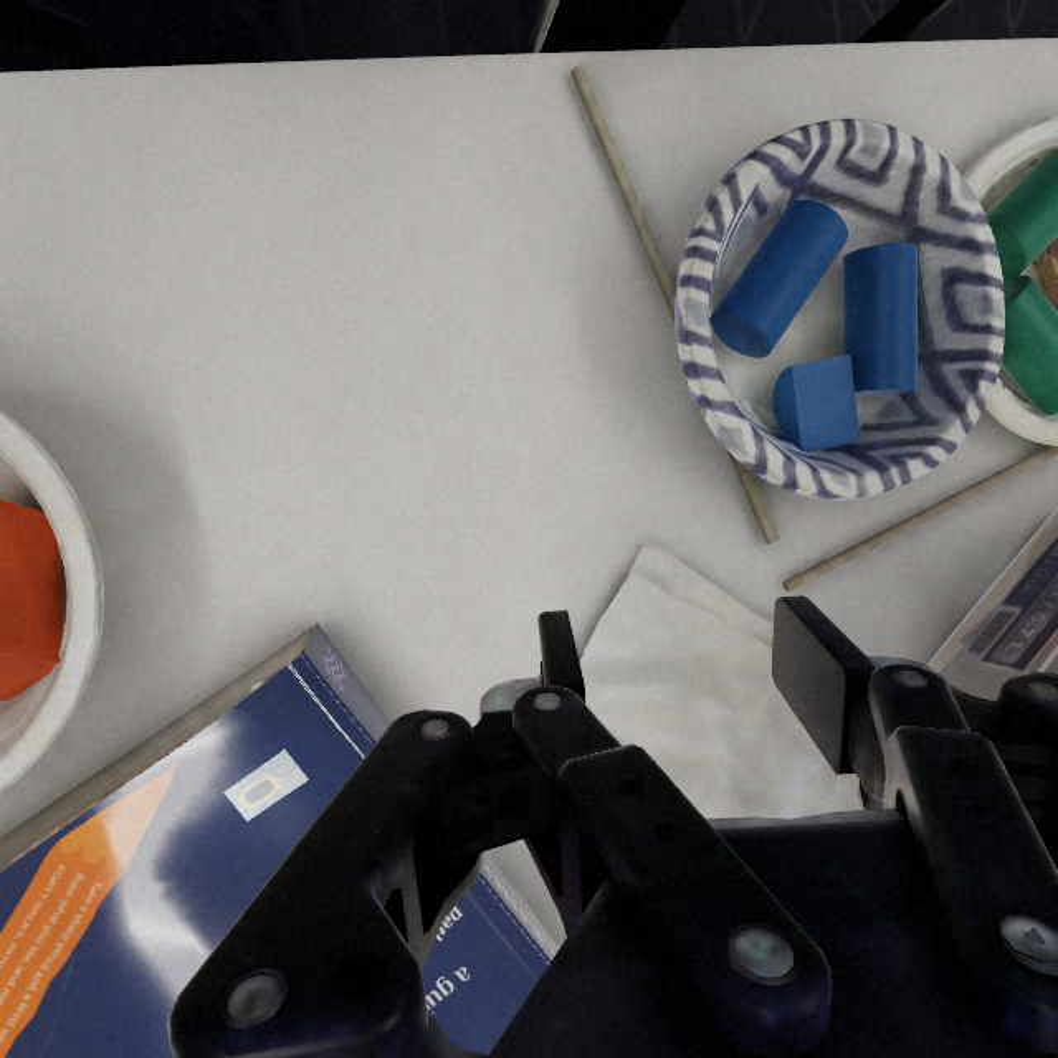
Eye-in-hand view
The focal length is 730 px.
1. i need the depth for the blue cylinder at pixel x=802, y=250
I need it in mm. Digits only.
295
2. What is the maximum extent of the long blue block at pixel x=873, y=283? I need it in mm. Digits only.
62
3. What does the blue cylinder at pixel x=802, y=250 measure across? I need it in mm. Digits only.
29
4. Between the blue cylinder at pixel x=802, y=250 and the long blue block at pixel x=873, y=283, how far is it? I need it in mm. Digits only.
38
